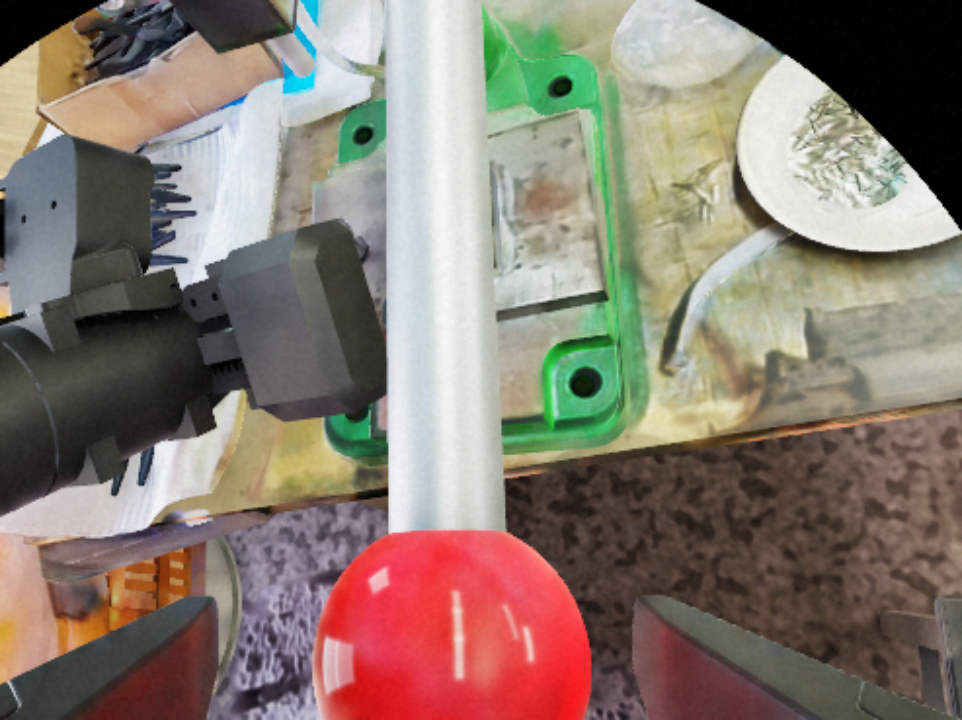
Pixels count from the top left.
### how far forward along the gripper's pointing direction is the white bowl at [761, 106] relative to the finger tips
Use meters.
Roughly 0.314 meters.

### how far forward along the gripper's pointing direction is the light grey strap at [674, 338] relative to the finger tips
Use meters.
Roughly 0.290 meters.

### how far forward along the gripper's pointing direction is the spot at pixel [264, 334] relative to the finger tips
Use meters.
Roughly 0.159 meters.

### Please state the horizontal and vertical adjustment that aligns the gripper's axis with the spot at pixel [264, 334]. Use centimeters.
You'd move 4.8 centimeters left and 2.1 centimeters up.

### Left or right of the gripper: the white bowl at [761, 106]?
The white bowl at [761, 106]? right.

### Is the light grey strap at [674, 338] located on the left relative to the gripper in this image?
no

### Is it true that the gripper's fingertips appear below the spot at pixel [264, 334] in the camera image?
Yes.

